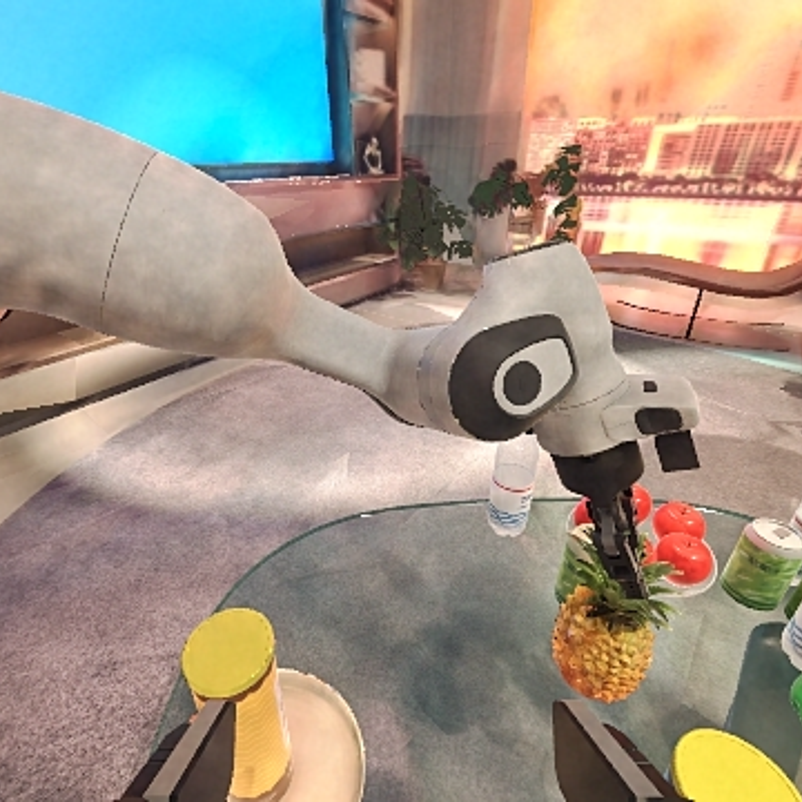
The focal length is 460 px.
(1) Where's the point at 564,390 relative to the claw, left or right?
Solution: Right
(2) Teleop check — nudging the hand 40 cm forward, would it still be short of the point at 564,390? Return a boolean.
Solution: False
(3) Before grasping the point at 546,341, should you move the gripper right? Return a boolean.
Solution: True
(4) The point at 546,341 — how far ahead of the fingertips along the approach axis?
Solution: Approx. 18.3 cm
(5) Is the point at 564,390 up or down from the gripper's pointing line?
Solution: Up
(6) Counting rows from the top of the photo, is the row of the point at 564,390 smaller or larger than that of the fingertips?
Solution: Smaller
